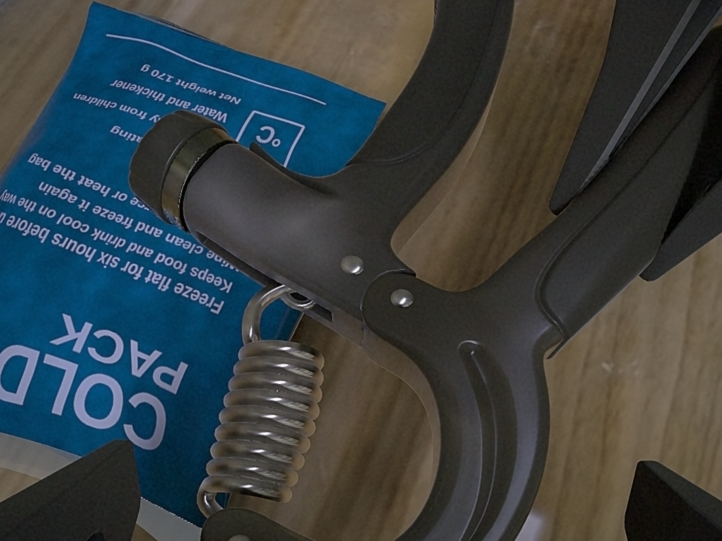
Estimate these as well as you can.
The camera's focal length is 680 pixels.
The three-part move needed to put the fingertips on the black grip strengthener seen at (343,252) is 0.8 centimetres to the left, 3.1 centimetres up and 2.5 centimetres forward.
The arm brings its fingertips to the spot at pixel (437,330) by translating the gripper 0.9 centimetres to the right, 2.1 centimetres up and 1.4 centimetres forward.
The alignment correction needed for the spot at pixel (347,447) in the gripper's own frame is 1.1 centimetres to the left and 5.9 centimetres down.
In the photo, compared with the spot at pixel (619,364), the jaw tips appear lower.
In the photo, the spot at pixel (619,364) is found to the right of the gripper.
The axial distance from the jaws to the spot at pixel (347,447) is 7.9 centimetres.
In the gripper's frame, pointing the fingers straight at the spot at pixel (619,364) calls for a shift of 7.8 centimetres to the right and 4.2 centimetres down.
